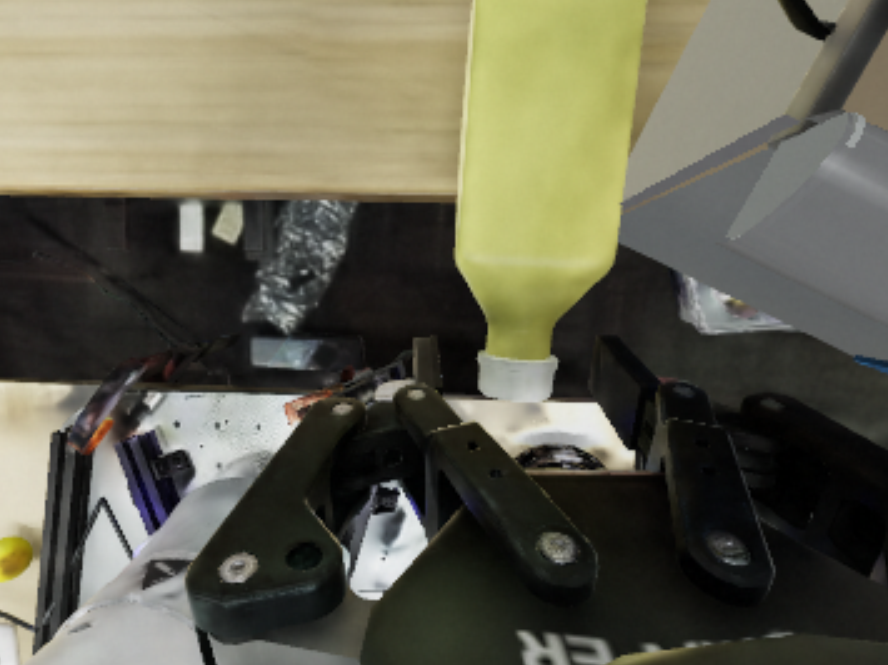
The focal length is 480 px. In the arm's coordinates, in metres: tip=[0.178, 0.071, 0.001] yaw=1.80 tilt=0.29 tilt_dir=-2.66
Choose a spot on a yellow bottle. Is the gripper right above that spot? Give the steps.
Yellow bottle: at (531, 31)
Spot straight below the gripper: (507, 350)
Error right in the picture ≈ 0.002 m
Error up in the picture ≈ 0.098 m
Picture right, in the arm's axes = (cos(yaw), sin(yaw)) = (cos(1.80), sin(1.80)) = (-0.227, 0.974)
Picture up, in the arm's axes = (-sin(yaw), cos(yaw)) = (-0.974, -0.227)
Move = error right × picture right + error up × picture up = 0.002 × (-0.227, 0.974) + 0.098 × (-0.974, -0.227) = (-0.096, -0.020) m
Target = tip + move = (0.178, 0.071) + (-0.096, -0.020) = (0.082, 0.051) m
Distance to move = √((-0.096)² + (-0.020)²) = 0.098 m
Lined up (within 0.02 m)? 0.098 ≥ 0.02, so no
